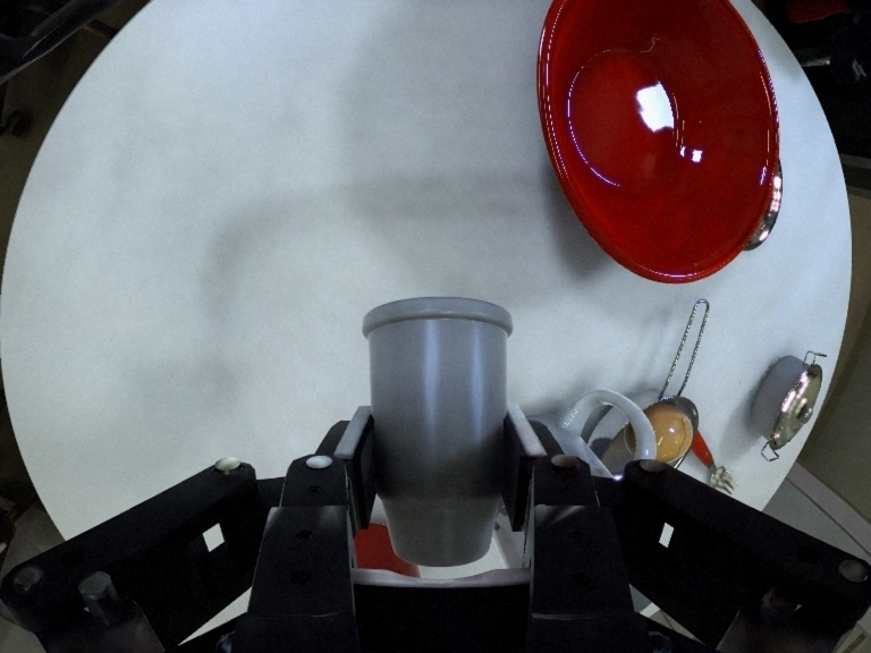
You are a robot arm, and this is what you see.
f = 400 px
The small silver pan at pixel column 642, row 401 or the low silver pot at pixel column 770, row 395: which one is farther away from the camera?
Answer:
the low silver pot
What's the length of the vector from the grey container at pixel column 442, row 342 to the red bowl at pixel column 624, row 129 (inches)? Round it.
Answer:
about 7 inches
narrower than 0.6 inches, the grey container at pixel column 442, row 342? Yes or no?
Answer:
no
